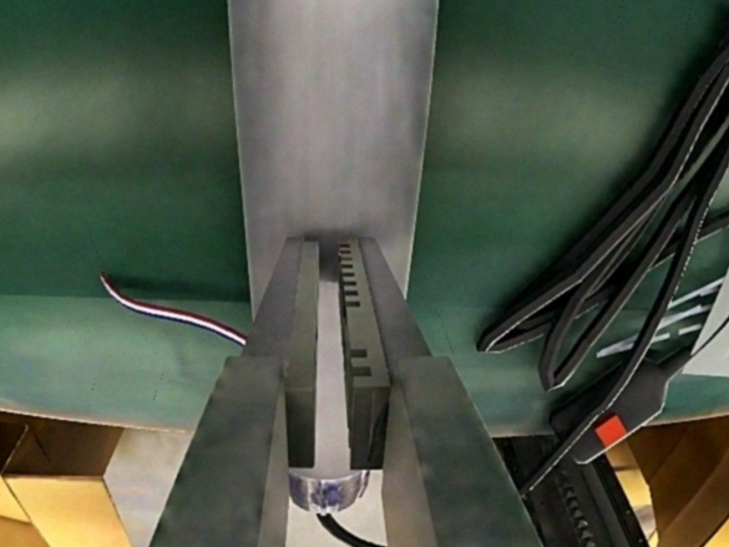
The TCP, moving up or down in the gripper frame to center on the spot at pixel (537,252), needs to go 1.2 cm down.
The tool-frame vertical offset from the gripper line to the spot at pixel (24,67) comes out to 5.3 cm up.
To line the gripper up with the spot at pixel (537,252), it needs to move 7.3 cm right.
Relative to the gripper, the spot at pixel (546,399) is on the right.
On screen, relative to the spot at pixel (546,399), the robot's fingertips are higher.
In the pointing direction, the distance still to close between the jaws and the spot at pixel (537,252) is 5.3 cm.
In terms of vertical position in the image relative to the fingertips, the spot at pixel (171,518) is further down.
